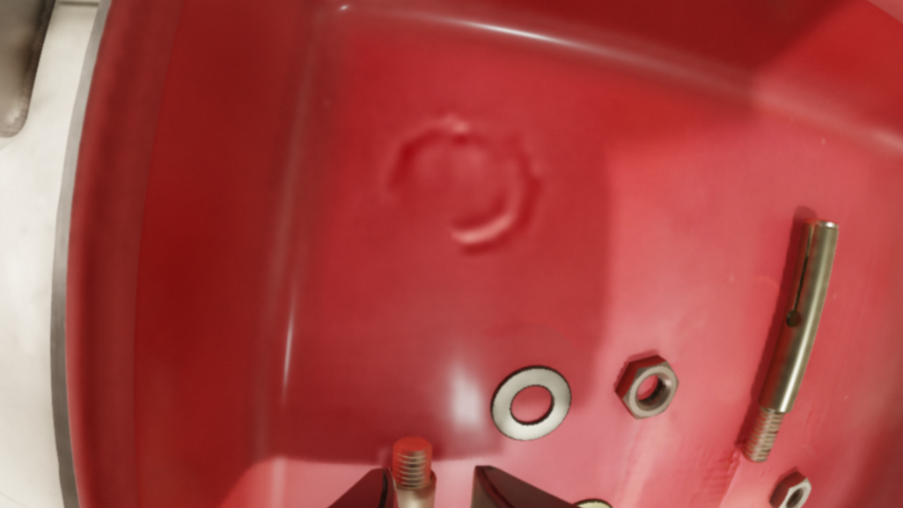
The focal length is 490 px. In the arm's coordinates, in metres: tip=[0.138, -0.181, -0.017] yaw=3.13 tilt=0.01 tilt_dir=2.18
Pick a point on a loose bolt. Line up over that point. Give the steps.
Loose bolt: at (796, 322)
Going straight down, the gripper lands at: (425, 471)
Gap right in the image ≈ 0.087 m
Gap up in the image ≈ 0.022 m
Image right, in the arm's axes = (cos(yaw), sin(yaw)) = (cos(3.13), sin(3.13)) = (-1.000, 0.012)
Image up, in the arm's axes = (-sin(yaw), cos(yaw)) = (-0.012, -1.000)
Move = gap right × image right + gap up × image up = 0.087 × (-1.000, 0.012) + 0.022 × (-0.012, -1.000) = (-0.087, -0.021) m
Goal = tip + move = (0.138, -0.181) + (-0.087, -0.021) = (0.051, -0.202) m
Length of the move = √((-0.087)² + (-0.021)²) = 0.089 m
Lined up before the move (within 0.02 m)? 0.089 ≥ 0.02, so no
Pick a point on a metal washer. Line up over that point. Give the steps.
Metal washer: at (547, 380)
Going straight down, the gripper lands at: (425, 471)
Gap right in the image ≈ 0.025 m
Gap up in the image ≈ 0.015 m
Image right, in the arm's axes = (cos(yaw), sin(yaw)) = (cos(3.13), sin(3.13)) = (-1.000, 0.012)
Image up, in the arm's axes = (-sin(yaw), cos(yaw)) = (-0.012, -1.000)
Move = gap right × image right + gap up × image up = 0.025 × (-1.000, 0.012) + 0.015 × (-0.012, -1.000) = (-0.025, -0.015) m
Goal = tip + move = (0.138, -0.181) + (-0.025, -0.015) = (0.113, -0.196) m
Length of the move = √((-0.025)² + (-0.015)²) = 0.029 m
Lined up before the move (within 0.02 m)? 0.029 ≥ 0.02, so no
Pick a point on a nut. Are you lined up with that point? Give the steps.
Nut: at (794, 482)
Going straight down, the gripper lands at: (425, 471)
Gap right in the image ≈ 0.104 m
Gap up in the image ≈ -0.028 m
Image right, in the arm's axes = (cos(yaw), sin(yaw)) = (cos(3.13), sin(3.13)) = (-1.000, 0.012)
Image up, in the arm's axes = (-sin(yaw), cos(yaw)) = (-0.012, -1.000)
Move = gap right × image right + gap up × image up = 0.104 × (-1.000, 0.012) + (-0.028) × (-0.012, -1.000) = (-0.104, 0.029) m
Goal = tip + move = (0.138, -0.181) + (-0.104, 0.029) = (0.034, -0.152) m
Length of the move = √((-0.104)² + 0.029²) = 0.108 m
Lined up (within 0.02 m)? 0.108 ≥ 0.02, so no
